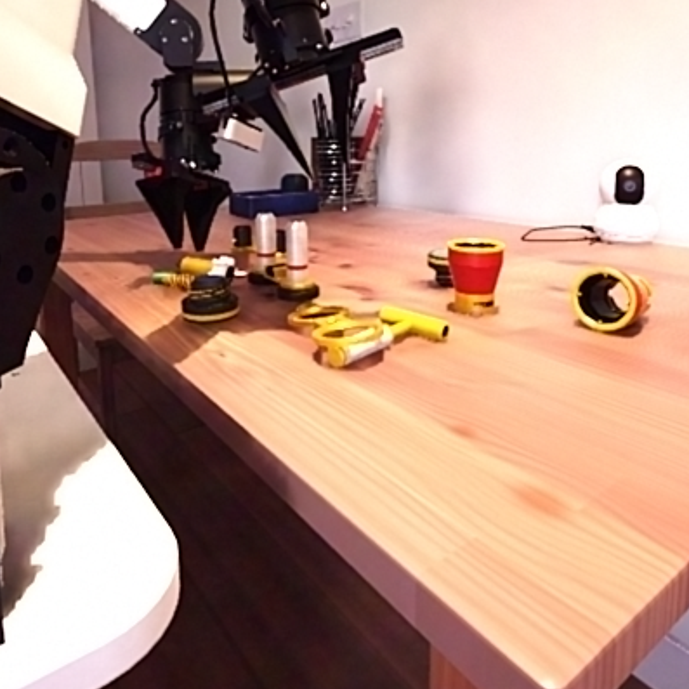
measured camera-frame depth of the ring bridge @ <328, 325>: 17.6 in
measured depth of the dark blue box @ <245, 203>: 42.6 in
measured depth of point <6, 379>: 13.9 in
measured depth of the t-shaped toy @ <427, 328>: 18.1 in
